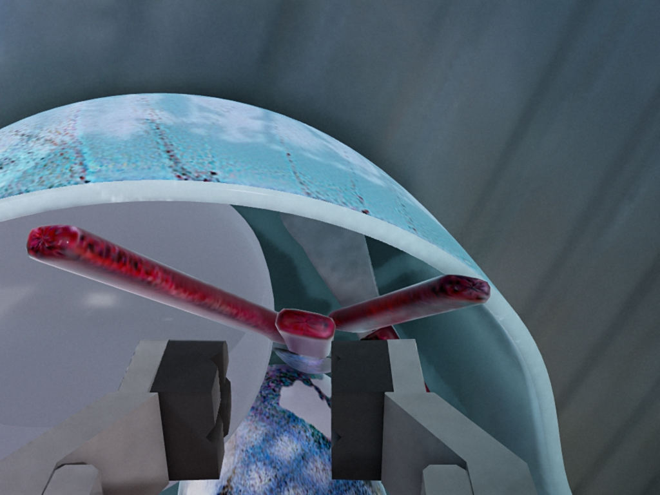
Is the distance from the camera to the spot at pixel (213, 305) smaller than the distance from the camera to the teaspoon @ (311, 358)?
yes
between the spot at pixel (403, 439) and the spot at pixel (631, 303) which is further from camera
spot at pixel (631, 303)
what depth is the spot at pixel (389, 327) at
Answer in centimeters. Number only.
22.5
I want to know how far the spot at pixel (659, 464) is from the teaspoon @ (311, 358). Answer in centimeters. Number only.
22.7
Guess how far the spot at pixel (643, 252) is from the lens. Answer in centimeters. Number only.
27.9
